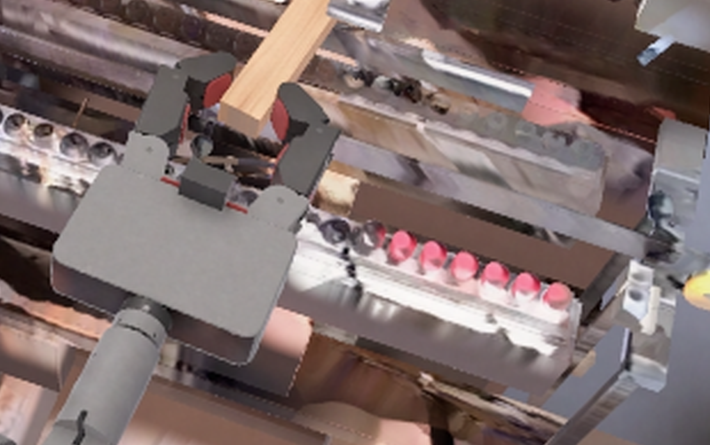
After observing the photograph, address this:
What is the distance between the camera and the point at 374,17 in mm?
1131

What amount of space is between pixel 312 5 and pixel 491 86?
19.9 cm

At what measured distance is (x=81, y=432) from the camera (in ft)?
2.795

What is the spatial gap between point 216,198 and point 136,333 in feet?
0.467

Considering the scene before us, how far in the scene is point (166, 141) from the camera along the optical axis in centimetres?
103.6

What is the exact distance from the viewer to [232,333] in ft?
3.012

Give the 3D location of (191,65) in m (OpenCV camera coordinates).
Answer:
(-0.150, -0.144, 1.087)

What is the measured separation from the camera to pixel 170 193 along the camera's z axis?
983 millimetres

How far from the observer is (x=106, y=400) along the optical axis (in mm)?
850

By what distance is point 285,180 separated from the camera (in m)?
1.025

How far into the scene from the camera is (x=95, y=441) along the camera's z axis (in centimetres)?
84.2

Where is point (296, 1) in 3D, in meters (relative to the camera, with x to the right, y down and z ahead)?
(-0.057, -0.217, 1.175)
